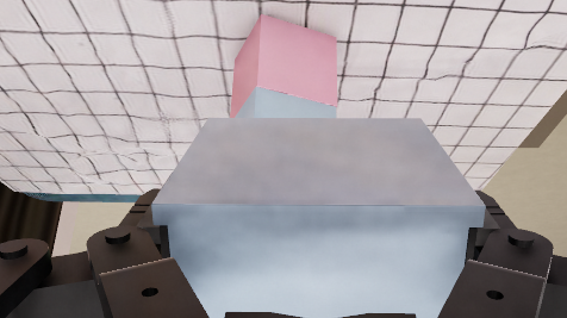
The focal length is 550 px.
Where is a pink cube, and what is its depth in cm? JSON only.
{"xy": [278, 50], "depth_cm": 44.6}
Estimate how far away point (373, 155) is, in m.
0.145
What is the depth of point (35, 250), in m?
0.105
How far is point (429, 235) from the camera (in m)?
0.117
